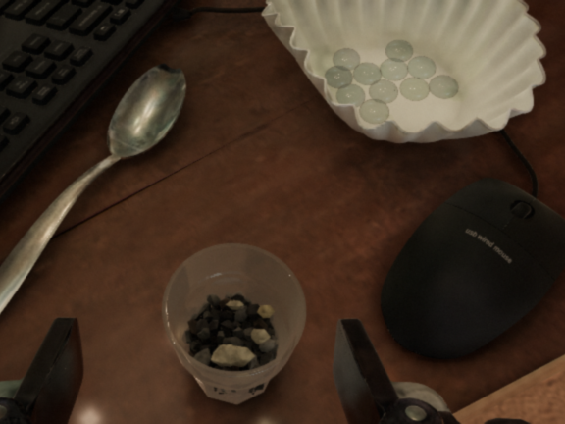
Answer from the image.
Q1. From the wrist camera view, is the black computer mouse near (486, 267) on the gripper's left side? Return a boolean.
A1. False

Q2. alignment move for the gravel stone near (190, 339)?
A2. Roughly 0.008 m left and 0.032 m down.

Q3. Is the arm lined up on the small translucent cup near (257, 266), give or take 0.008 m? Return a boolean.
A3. False

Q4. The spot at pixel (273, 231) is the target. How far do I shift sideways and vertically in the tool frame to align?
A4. It's 0.034 m right and 0.016 m down in the gripper's frame.

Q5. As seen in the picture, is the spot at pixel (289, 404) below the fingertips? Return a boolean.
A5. True.

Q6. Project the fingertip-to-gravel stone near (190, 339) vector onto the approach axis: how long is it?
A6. 0.040 m ahead.

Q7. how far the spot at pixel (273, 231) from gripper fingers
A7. Estimated at 0.121 m.

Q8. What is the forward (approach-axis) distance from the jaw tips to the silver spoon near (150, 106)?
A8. The silver spoon near (150, 106): 0.184 m.

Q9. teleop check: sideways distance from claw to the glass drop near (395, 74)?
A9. Roughly 0.117 m right.

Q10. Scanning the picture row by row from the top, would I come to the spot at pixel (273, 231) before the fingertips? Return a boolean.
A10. True.

